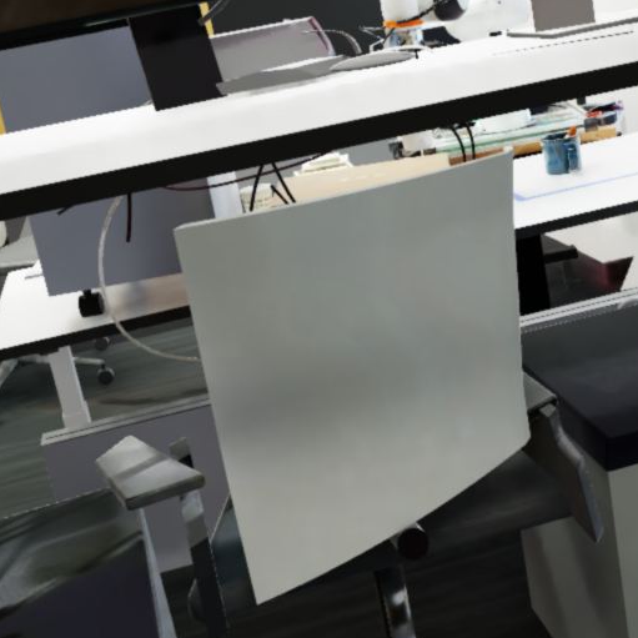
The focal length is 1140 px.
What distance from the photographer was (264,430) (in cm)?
151.4

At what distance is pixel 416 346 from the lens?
1.464 meters

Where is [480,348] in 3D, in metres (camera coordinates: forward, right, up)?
(1.502, 0.212, -0.040)

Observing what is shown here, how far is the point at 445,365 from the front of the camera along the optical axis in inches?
58.94

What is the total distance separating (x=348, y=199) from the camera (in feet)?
4.306

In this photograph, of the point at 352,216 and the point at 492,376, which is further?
the point at 492,376

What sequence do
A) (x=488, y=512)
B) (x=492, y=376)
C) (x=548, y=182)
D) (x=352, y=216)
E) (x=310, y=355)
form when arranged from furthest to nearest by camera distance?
(x=548, y=182) > (x=488, y=512) > (x=492, y=376) > (x=310, y=355) > (x=352, y=216)

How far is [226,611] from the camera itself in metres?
1.593

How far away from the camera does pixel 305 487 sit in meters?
1.555

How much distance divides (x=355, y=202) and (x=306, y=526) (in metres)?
0.483

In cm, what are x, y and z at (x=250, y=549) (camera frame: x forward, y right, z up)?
(157.4, -9.3, -31.5)

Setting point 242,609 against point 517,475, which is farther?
point 517,475

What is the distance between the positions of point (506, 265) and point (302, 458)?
14.81 inches

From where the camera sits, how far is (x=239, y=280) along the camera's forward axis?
4.433 feet

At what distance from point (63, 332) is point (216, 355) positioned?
3.336 ft

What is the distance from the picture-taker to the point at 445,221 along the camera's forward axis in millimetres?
1379

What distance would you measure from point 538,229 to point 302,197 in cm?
52.5
